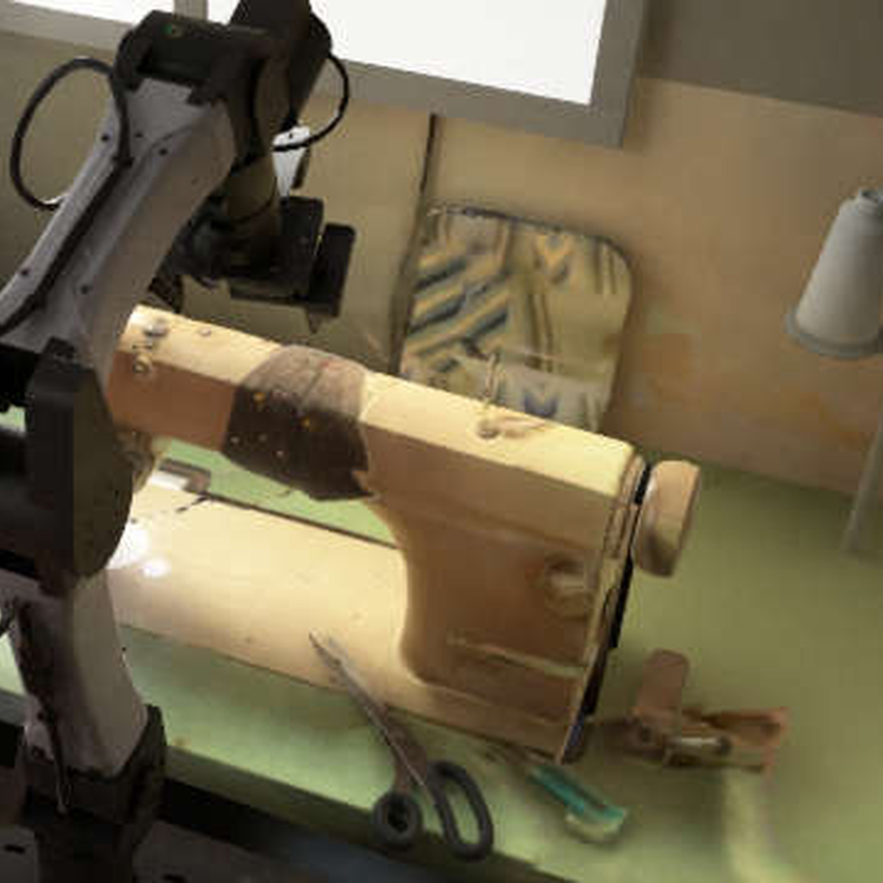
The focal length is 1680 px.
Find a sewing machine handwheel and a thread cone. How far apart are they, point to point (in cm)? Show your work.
Sewing machine handwheel: pixel (656, 511), depth ≈ 113.6 cm
Thread cone: pixel (864, 234), depth ≈ 123.7 cm
Difference across the image ≈ 26.9 cm
Depth difference = 123.7 - 113.6 = 10.1 cm
Total distance = √(difference across the image² + depth difference²) = √(26.9² + 10.1²) = 28.7 cm
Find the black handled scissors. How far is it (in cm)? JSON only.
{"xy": [388, 727], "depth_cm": 122.9}
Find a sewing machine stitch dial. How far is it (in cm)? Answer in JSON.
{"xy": [572, 580], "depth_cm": 115.9}
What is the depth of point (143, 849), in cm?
206.4
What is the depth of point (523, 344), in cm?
148.0
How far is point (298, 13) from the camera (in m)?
0.977
